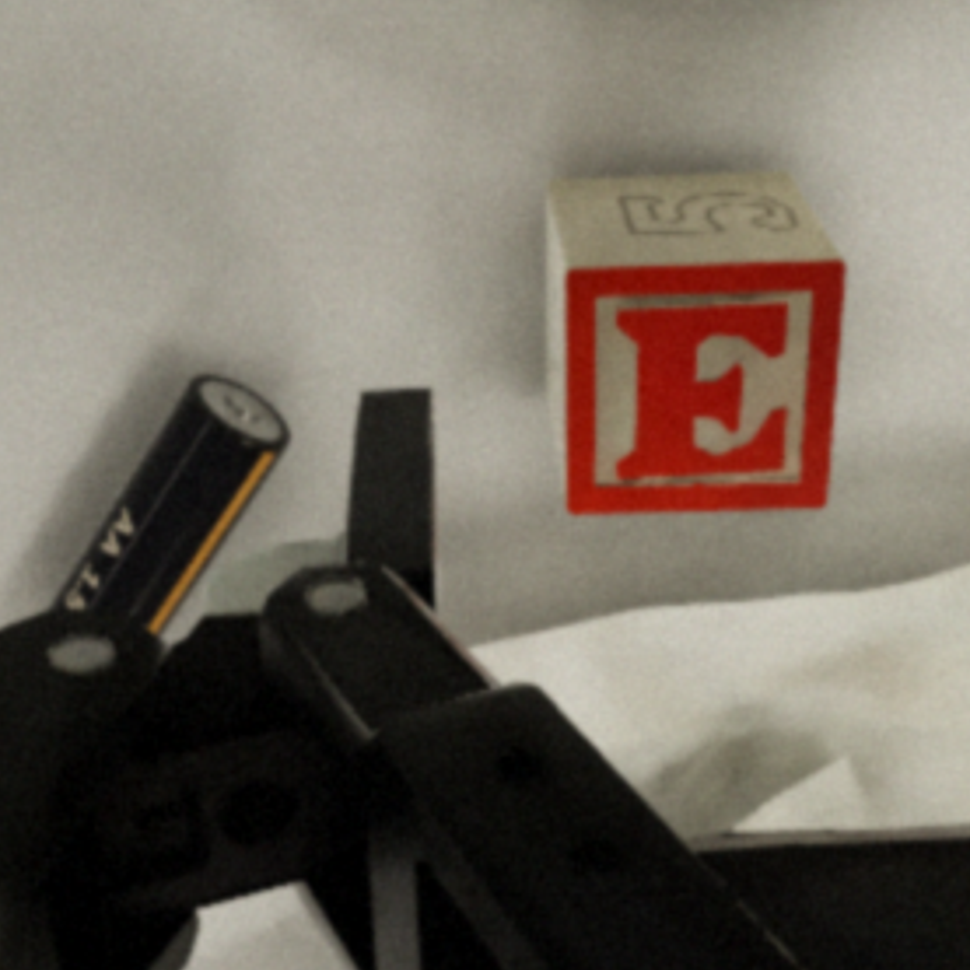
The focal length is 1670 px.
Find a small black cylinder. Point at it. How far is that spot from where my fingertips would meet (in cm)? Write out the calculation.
Where the fingertips would meet: at (708, 445), depth ≈ 17.4 cm
Small black cylinder: at (166, 492), depth ≈ 20.3 cm
Forward = object depth - fingertip depth = 20.3 - 17.4 = 2.9 cm
Right of the fingertips ≈ -6.2 cm
Down from the fingertips ≈ 0.4 cm
Total distance = √(forward² + right² + down²) = √(2.9² + (-6.2)² + 0.4²) = 6.9 cm
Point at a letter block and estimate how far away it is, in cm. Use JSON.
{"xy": [681, 418], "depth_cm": 18.2}
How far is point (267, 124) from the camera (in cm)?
19.7
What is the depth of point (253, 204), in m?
0.202
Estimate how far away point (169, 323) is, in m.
0.208
